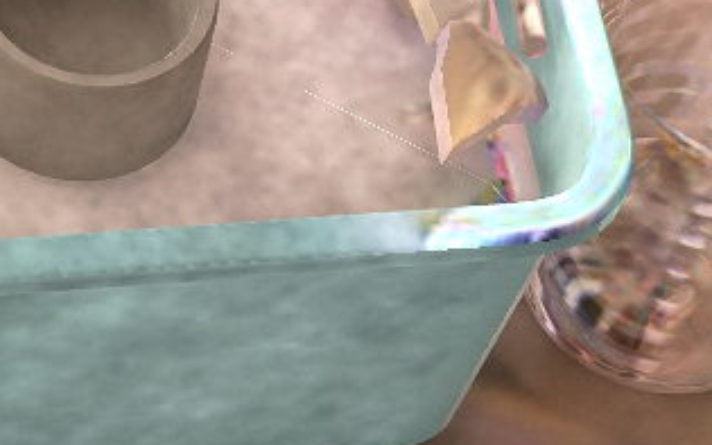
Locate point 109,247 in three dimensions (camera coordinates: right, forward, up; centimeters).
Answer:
(-6.7, 117.0, -0.7)

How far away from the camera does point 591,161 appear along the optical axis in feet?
3.98

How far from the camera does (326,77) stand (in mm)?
1247

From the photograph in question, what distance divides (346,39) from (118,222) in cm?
9.5

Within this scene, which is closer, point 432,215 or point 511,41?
point 432,215

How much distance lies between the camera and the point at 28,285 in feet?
3.82

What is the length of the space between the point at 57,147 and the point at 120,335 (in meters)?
0.06

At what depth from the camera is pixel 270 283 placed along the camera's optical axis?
3.980 ft

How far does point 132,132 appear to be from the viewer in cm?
119.6

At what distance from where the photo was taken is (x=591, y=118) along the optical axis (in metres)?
1.22

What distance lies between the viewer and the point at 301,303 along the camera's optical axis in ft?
4.03

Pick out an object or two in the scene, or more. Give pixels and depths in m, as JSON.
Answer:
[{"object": "grey cup", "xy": [50, 80], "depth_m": 1.173}, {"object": "tan angular chunk", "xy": [484, 71], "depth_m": 1.212}]

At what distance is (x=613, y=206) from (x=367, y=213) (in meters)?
0.07

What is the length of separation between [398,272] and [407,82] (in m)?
0.06

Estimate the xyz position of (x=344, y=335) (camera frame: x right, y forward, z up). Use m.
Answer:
(-0.003, 1.249, -0.033)

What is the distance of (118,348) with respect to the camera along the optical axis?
4.039 ft

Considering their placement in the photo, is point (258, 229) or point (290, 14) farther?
point (290, 14)
